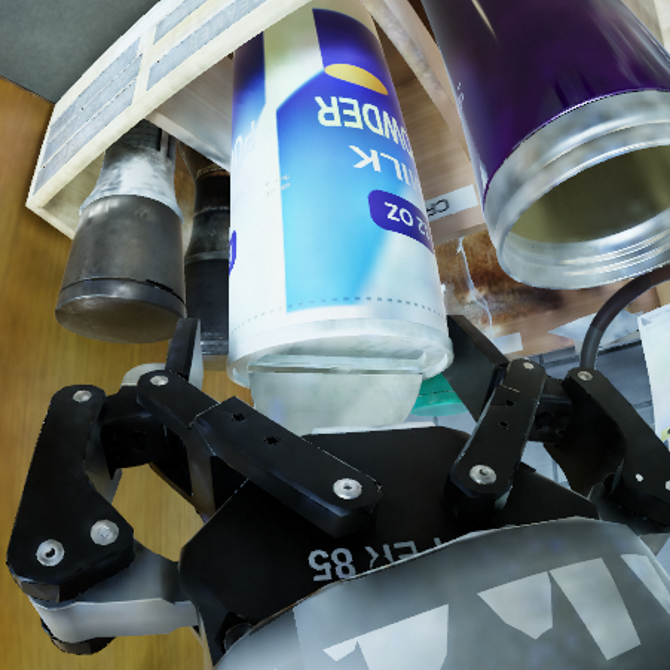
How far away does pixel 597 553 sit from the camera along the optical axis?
1.70 inches

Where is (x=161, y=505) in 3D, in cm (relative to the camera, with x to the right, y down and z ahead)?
(-9.9, 10.1, 25.4)

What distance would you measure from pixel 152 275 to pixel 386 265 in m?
0.095

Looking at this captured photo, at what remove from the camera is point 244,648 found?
4.6 cm

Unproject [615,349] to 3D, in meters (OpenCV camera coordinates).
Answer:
(0.226, 0.012, 0.340)

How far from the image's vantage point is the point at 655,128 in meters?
0.085

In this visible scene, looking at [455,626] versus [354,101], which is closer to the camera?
[455,626]

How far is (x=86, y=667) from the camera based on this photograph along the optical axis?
18.2cm

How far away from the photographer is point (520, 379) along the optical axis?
123 millimetres

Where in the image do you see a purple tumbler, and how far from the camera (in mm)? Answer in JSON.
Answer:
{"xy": [510, 11], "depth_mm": 112}

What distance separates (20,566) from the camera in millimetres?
57

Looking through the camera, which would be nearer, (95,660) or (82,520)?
(82,520)

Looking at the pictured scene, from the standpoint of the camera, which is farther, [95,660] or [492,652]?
[95,660]

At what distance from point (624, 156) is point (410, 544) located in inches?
6.35

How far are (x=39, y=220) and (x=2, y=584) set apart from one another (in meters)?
0.193

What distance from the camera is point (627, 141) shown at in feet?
0.285

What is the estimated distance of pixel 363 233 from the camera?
0.139 m

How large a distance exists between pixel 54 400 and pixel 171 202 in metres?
0.127
